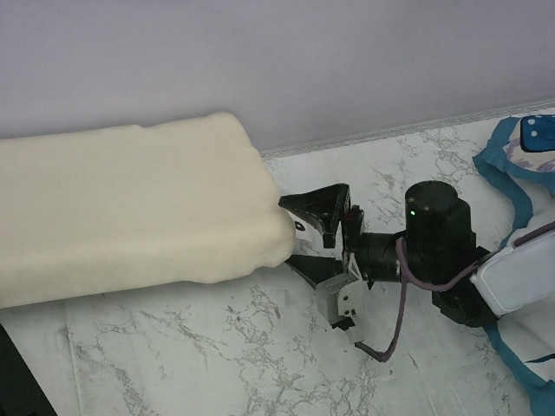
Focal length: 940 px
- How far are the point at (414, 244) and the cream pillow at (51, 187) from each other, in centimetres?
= 45.0
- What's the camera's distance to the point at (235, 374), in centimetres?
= 109.0
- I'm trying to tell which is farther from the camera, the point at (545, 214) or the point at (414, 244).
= point at (545, 214)
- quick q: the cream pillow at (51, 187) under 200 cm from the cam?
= yes
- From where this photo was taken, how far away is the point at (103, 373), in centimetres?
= 109.6
